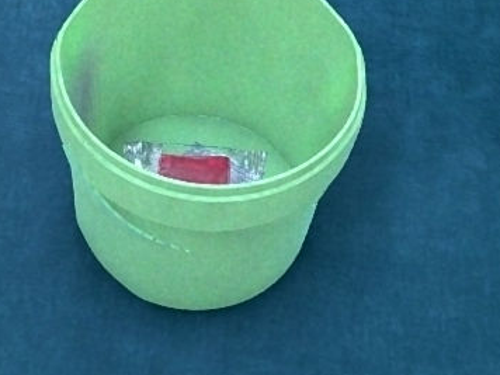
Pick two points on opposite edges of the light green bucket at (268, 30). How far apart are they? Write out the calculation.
Actual span ≈ 13.7 cm
Edges: (52, 50), (324, 192)
Span in pixels = √((324 - 52)² + (192 - 50)²) = 307 px
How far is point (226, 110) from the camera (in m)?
0.735
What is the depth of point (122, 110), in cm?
71.9
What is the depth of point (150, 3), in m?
0.669
